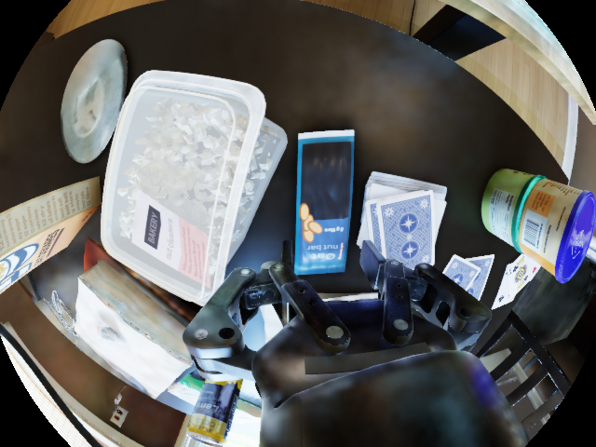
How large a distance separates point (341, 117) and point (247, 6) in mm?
158

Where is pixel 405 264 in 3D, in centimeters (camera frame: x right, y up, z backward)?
(11.5, -4.3, -21.3)

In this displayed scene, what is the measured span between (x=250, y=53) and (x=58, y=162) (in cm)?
36.9

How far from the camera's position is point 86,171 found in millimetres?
204

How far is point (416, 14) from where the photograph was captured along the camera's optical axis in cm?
60.1

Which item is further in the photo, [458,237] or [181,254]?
[458,237]

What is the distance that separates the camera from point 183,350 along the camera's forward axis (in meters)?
0.205

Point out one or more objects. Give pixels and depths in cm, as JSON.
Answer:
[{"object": "snack bar wrapper", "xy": [318, 232], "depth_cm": 19.8}, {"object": "small container", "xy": [542, 201], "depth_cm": 10.5}, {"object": "yellow drink can", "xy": [209, 408], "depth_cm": 20.2}, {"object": "cereal box", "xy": [76, 206], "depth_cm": 17.2}, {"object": "black chair", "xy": [513, 321], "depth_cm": 44.9}, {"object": "round dish", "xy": [92, 133], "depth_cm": 18.3}]

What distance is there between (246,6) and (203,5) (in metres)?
0.053

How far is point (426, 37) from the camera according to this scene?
23.3 cm

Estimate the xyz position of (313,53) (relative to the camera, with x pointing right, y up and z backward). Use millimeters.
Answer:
(14, 155, -158)

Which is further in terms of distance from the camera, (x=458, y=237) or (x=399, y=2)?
(x=399, y=2)

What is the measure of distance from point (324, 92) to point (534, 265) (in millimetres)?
429

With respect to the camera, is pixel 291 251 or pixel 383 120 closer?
pixel 291 251

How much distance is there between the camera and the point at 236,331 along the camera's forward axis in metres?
0.073

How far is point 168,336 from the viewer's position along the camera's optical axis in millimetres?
205

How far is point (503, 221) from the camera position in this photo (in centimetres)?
15.7

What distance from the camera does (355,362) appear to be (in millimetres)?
61
